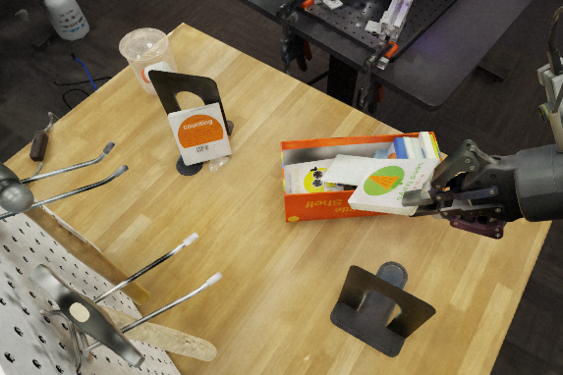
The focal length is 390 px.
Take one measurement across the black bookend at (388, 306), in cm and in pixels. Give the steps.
Real span ≈ 11.8 cm
Endpoints: (345, 281), (420, 325)
Apparent span = √((420 − 345)² + (325 − 281)²) = 87 px
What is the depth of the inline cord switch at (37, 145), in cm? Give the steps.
Real span ≈ 6.4 cm
Endpoints: (34, 161), (42, 130)
Apparent span = √((42 − 34)² + (161 − 130)²) = 32 px
Distance from the camera = focal length × real span / apparent span = 390 × 6.4 / 32 = 78.0 cm
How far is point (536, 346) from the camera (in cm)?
131.5
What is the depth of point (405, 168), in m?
0.52
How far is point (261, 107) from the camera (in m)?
0.81
